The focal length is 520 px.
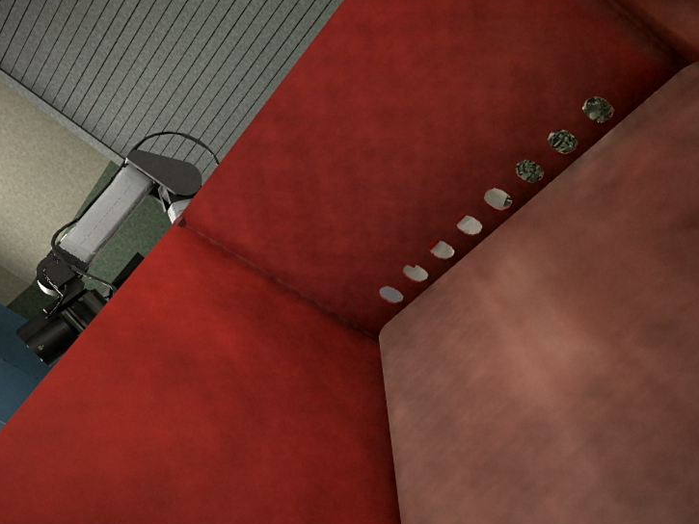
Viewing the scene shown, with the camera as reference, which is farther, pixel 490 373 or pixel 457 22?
pixel 457 22

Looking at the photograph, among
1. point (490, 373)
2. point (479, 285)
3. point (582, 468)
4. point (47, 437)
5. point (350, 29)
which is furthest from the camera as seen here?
point (350, 29)

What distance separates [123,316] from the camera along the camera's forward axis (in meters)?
0.23

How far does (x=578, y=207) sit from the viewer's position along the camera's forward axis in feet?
0.72

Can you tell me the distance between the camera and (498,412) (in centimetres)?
18.1

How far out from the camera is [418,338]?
259 mm

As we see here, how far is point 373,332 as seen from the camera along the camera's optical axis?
33.0 centimetres

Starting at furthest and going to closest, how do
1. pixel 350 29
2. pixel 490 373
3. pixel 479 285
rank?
pixel 350 29 → pixel 479 285 → pixel 490 373

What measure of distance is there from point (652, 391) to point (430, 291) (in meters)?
0.15

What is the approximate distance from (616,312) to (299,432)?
0.13 m

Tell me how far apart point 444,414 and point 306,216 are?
153 millimetres

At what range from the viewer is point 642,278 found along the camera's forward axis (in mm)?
166

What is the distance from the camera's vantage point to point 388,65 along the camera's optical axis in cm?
27.2

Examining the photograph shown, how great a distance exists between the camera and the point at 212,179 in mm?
319

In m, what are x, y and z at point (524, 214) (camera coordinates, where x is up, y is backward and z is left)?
(0.023, -0.251, -0.085)

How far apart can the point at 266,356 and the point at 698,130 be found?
20.5cm

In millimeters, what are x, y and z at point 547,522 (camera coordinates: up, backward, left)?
(-71, -140, -54)

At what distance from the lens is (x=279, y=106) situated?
29.4cm

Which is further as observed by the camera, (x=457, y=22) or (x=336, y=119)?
(x=336, y=119)

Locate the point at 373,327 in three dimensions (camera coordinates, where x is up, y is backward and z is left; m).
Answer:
(-0.041, -0.329, -0.015)

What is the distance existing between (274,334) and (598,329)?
0.16m

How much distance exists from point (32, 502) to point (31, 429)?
0.03 m

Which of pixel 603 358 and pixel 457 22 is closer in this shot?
pixel 603 358
